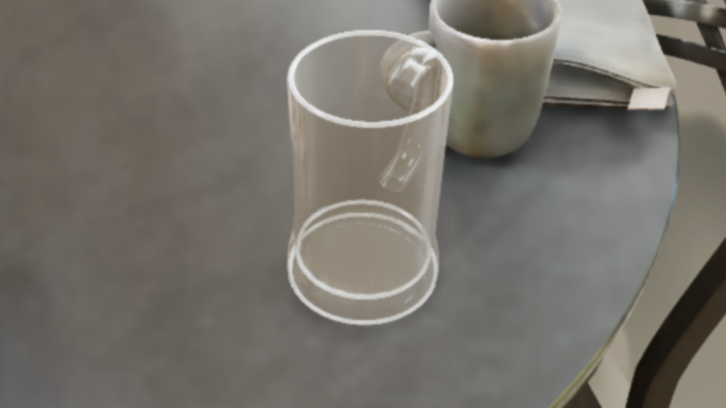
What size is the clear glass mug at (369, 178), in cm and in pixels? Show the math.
True size ~ 17.4 cm
Endpoints: (369, 30), (369, 324)
Apparent size = 324 - 30 = 294 px
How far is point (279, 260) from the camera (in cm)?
56.9
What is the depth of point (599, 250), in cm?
56.5
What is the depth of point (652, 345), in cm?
85.3
